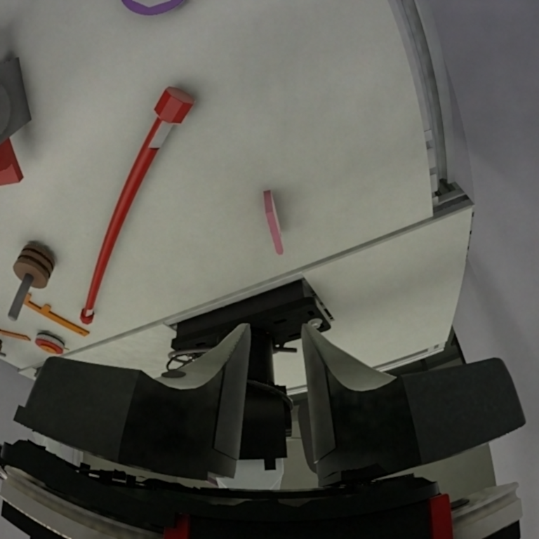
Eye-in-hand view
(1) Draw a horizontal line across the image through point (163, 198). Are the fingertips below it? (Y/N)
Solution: Y.
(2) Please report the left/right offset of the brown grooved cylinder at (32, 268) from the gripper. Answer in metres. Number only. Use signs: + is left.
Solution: 0.242
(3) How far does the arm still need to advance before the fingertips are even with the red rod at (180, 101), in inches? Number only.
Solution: 3.2
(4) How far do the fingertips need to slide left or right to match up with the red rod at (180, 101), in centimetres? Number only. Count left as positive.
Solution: 5.3
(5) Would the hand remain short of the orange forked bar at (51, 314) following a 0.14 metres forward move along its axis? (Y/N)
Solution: N.
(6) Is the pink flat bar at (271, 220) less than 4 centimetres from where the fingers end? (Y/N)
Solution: N.
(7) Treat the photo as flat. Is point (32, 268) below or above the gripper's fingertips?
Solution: Above.
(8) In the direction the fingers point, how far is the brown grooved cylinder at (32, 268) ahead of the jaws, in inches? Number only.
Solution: 2.6
